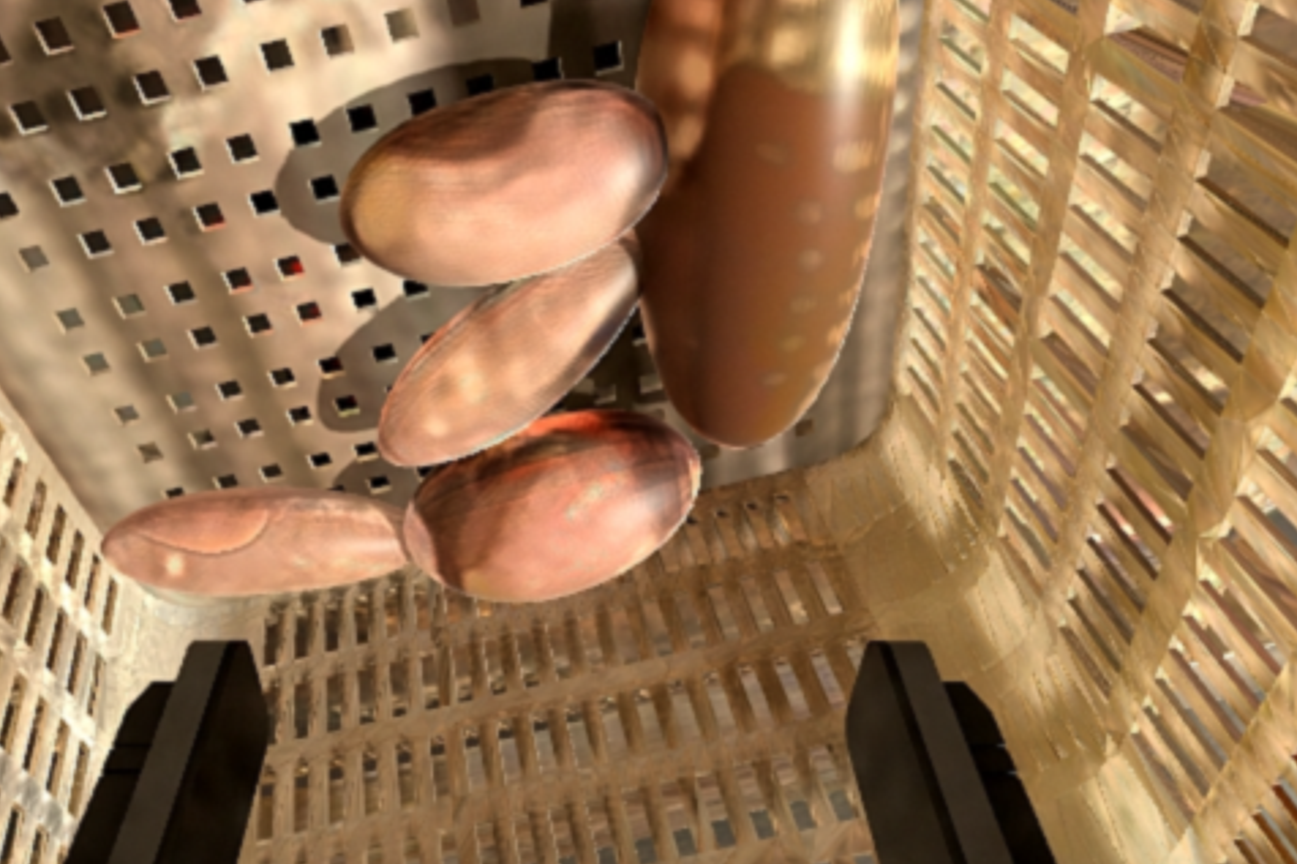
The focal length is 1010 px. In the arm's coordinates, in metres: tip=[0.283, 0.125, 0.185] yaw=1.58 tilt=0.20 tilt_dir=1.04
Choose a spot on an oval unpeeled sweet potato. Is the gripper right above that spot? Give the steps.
Oval unpeeled sweet potato: pixel (519, 164)
Going straight down, the gripper lands at: (429, 63)
Error right in the image ≈ 0.020 m
Error up in the image ≈ -0.012 m
Image right, in the arm's axes = (cos(yaw), sin(yaw)) = (cos(1.58), sin(1.58)) = (-0.009, 1.000)
Image up, in the arm's axes = (-sin(yaw), cos(yaw)) = (-1.000, -0.009)
Move = error right × image right + error up × image up = 0.020 × (-0.009, 1.000) + (-0.012) × (-1.000, -0.009) = (0.012, 0.020) m
New position = tip + move = (0.283, 0.125) + (0.012, 0.020) = (0.295, 0.145) m
Distance to move = √(0.012² + 0.020²) = 0.023 m
Lined up (within 0.02 m)? 0.023 ≥ 0.02, so no
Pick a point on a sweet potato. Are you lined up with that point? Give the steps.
Sweet potato: pixel (775, 140)
Going straight down, the gripper lands at: (429, 63)
Error right in the image ≈ 0.087 m
Error up in the image ≈ -0.003 m
Image right, in the arm's axes = (cos(yaw), sin(yaw)) = (cos(1.58), sin(1.58)) = (-0.009, 1.000)
Image up, in the arm's axes = (-sin(yaw), cos(yaw)) = (-1.000, -0.009)
Move = error right × image right + error up × image up = 0.087 × (-0.009, 1.000) + (-0.003) × (-1.000, -0.009) = (0.002, 0.087) m
New position = tip + move = (0.283, 0.125) + (0.002, 0.087) = (0.285, 0.212) m
Distance to move = √(0.002² + 0.087²) = 0.087 m
Lined up (within 0.02 m)? 0.087 ≥ 0.02, so no
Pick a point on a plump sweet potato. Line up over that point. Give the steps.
Plump sweet potato: pixel (587, 497)
Going straight down, the gripper lands at: (429, 63)
Error right in the image ≈ 0.041 m
Error up in the image ≈ -0.134 m
Image right, in the arm's axes = (cos(yaw), sin(yaw)) = (cos(1.58), sin(1.58)) = (-0.009, 1.000)
Image up, in the arm's axes = (-sin(yaw), cos(yaw)) = (-1.000, -0.009)
Move = error right × image right + error up × image up = 0.041 × (-0.009, 1.000) + (-0.134) × (-1.000, -0.009) = (0.134, 0.042) m
New position = tip + move = (0.283, 0.125) + (0.134, 0.042) = (0.417, 0.167) m
Distance to move = √(0.134² + 0.042²) = 0.140 m
Lined up before moving (within 0.02 m)? 0.140 ≥ 0.02, so no
